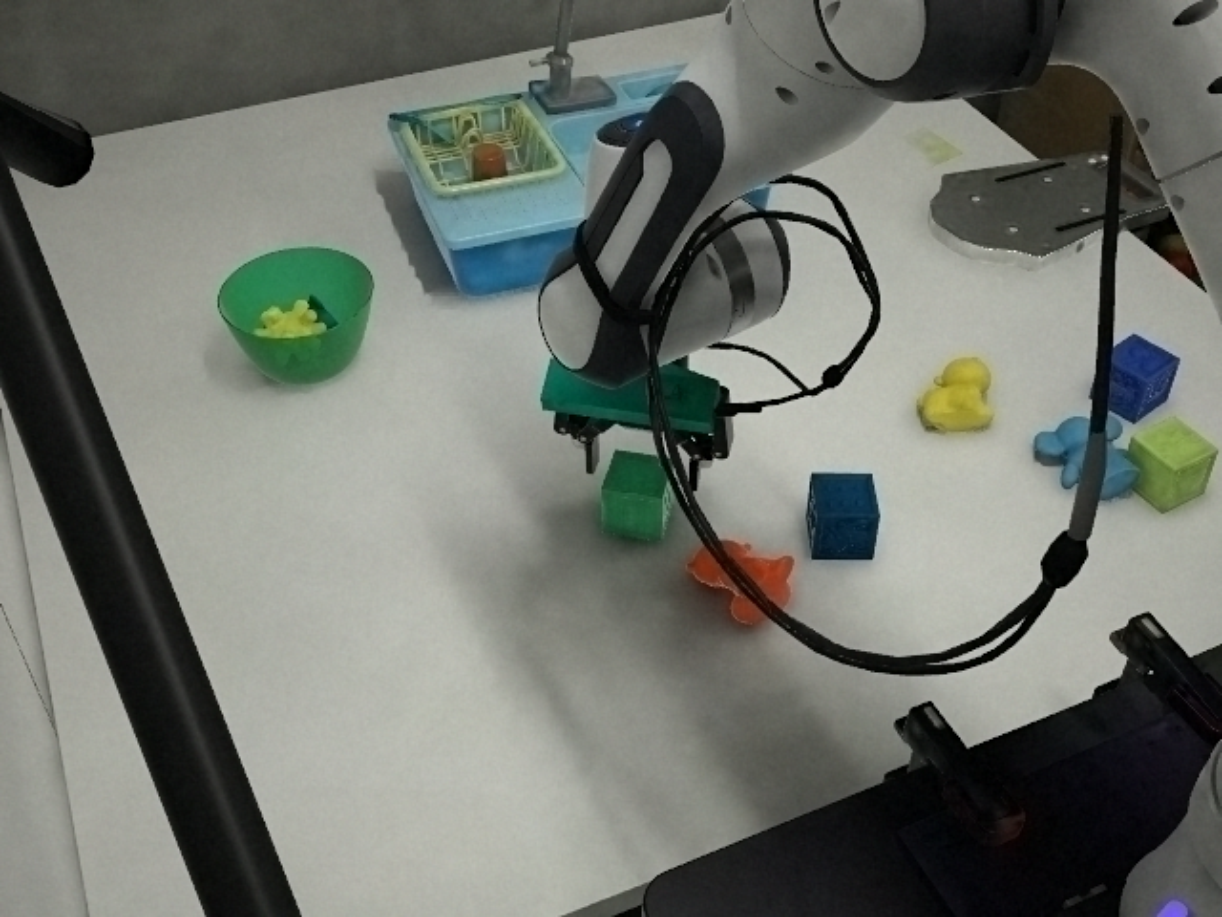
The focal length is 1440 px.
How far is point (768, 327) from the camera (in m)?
1.51
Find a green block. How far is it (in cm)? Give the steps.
Position in the image: (640, 503)
Edge pixels: (630, 536), (644, 454)
Size in pixels = sqrt((644 - 630)^2 + (536 - 454)^2) = 83 px
Real size: about 7.4 cm
Depth = focal length * real size / size in pixels = 1440 * 7.4 / 83 = 128.4 cm
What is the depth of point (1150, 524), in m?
1.29
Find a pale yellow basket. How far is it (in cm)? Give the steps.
Position in the image: (422, 161)
Edge pixels: (414, 159), (547, 135)
Size in pixels = sqrt((547 - 414)^2 + (159 - 135)^2) = 135 px
Real size: about 14.9 cm
Depth = focal length * real size / size in pixels = 1440 * 14.9 / 135 = 158.9 cm
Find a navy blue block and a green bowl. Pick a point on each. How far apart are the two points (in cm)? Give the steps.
Navy blue block: at (846, 512), depth: about 122.6 cm
Green bowl: at (241, 304), depth: about 145.4 cm
Offset in the image plane: about 60.7 cm
Depth offset = 145.4 - 122.6 = 22.8 cm
Straight-line distance = sqrt(offset in the image plane^2 + depth offset^2) = sqrt(60.7^2 + 22.8^2) = 64.8 cm
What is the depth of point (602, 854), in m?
1.05
